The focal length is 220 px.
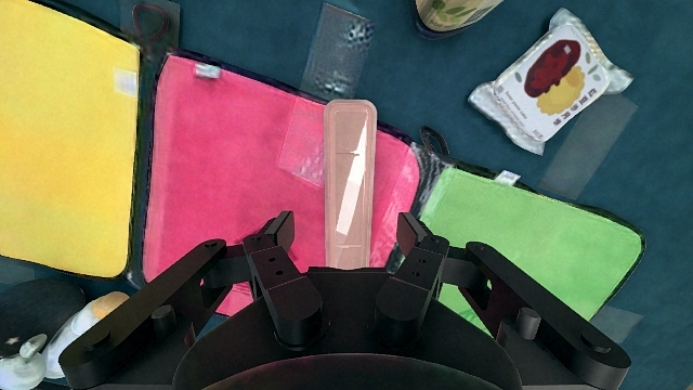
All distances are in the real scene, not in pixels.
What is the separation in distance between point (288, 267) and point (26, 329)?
14.18 inches

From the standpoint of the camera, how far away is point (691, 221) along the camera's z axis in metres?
0.27

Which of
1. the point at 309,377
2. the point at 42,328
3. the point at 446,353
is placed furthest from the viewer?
the point at 42,328

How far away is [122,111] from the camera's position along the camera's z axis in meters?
0.22

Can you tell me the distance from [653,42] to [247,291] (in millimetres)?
509

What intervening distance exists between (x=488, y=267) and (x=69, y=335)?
413 millimetres

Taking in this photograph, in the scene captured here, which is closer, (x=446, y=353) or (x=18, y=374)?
(x=446, y=353)

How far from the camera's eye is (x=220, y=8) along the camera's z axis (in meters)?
0.20

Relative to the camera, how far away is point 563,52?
197 mm

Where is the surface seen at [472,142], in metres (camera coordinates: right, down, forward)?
(0.136, -0.057, 0.237)

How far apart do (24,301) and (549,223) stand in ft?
1.92

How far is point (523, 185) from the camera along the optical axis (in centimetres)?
24.7

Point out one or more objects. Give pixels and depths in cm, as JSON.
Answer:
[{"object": "white snack packet", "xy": [571, 72], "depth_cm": 20.0}, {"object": "clear tape", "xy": [336, 63], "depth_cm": 21.4}, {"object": "long pink box", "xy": [354, 198], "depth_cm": 22.2}]

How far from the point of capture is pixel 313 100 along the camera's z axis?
0.718 ft

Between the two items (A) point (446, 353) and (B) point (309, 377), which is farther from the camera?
(A) point (446, 353)

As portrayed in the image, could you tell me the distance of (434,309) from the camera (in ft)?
0.22

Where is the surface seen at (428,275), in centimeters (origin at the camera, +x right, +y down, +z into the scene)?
(2.7, 2.7, 7.3)

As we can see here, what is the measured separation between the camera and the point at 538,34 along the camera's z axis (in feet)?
0.68
